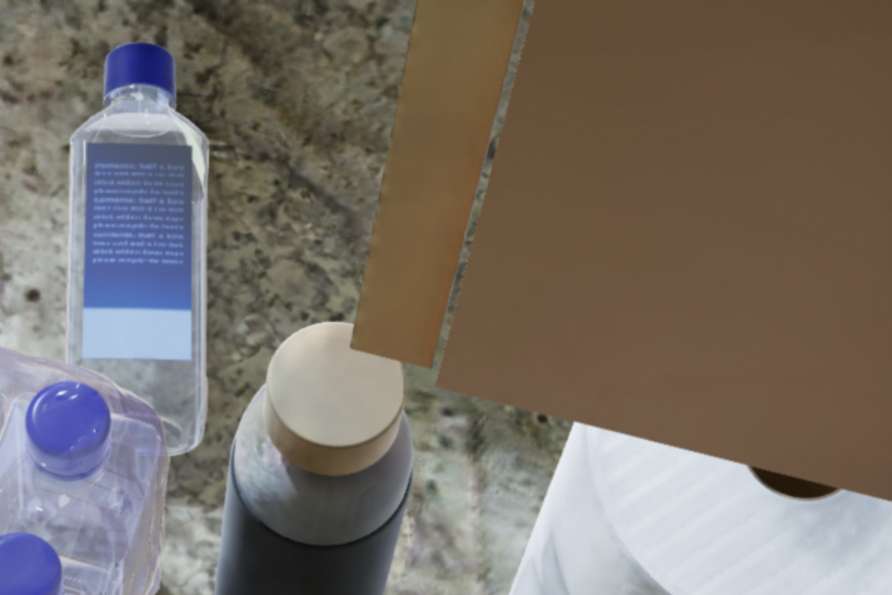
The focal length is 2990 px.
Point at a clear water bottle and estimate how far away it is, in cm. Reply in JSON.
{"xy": [125, 327], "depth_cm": 123.3}
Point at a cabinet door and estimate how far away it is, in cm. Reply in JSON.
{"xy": [481, 46], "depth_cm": 53.3}
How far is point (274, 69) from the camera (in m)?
1.358
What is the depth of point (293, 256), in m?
1.320
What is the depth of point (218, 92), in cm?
135.1
